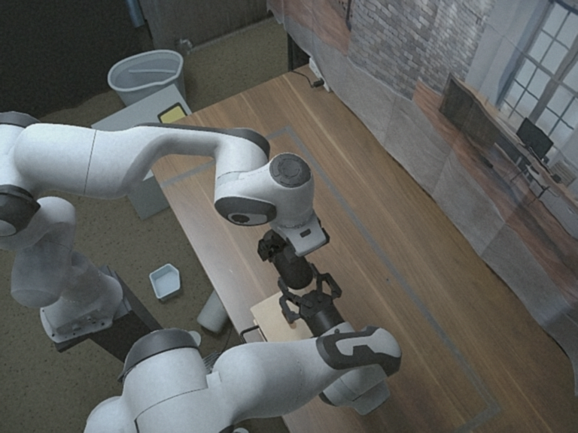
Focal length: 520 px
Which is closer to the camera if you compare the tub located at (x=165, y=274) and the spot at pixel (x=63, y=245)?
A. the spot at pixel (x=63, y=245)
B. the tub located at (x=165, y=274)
A.

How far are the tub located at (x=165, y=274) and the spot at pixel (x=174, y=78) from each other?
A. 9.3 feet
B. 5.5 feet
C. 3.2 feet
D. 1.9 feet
C.

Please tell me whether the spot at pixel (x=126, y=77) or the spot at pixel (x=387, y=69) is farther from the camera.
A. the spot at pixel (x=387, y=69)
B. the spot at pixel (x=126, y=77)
B.

